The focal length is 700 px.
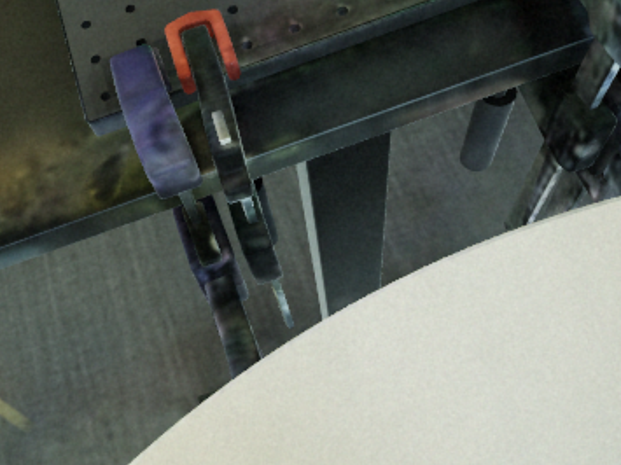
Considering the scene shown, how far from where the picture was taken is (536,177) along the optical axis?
46.3cm

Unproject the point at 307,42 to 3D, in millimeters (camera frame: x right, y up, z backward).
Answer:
(-3, 94, -347)

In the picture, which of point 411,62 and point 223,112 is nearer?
point 223,112

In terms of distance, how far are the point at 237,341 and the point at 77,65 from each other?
0.165m

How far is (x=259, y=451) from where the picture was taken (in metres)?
0.265

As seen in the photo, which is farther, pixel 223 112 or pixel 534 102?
pixel 534 102

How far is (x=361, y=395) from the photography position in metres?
0.271

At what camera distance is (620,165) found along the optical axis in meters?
0.403

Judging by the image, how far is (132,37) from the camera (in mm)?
357

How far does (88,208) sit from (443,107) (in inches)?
7.25

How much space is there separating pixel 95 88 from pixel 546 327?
0.776 ft

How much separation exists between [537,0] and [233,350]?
23.0 centimetres

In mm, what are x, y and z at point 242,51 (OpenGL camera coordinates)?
(-35, 91, -348)

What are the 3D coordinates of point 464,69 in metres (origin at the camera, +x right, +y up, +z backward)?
(0.073, 0.080, -0.349)

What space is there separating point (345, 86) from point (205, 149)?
0.076 metres

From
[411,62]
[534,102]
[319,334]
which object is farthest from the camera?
[534,102]

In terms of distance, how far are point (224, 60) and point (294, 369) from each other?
0.150 metres

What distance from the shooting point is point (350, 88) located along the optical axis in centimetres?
34.9

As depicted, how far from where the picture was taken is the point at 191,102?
0.352 meters

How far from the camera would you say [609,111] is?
0.377 metres

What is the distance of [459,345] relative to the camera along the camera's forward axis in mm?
277

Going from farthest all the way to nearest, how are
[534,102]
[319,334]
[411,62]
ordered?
[534,102]
[411,62]
[319,334]
